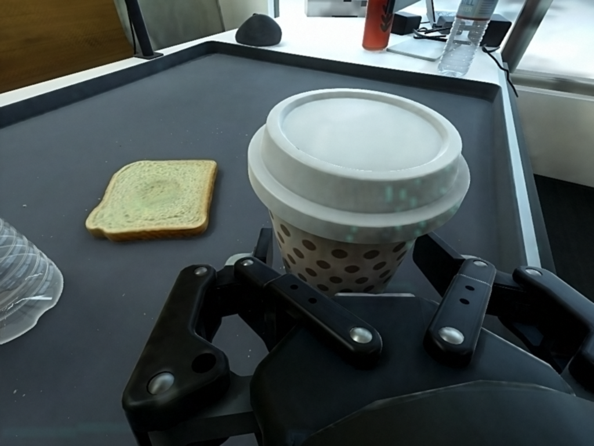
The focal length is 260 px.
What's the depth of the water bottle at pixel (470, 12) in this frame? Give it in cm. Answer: 47.8 cm
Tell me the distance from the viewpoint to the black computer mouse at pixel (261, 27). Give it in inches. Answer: 26.6 in
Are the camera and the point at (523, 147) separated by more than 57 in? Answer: No
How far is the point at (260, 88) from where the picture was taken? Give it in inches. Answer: 18.8 in
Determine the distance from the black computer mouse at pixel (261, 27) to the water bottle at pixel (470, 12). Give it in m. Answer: 0.467 m
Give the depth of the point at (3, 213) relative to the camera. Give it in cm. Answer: 24.1 cm
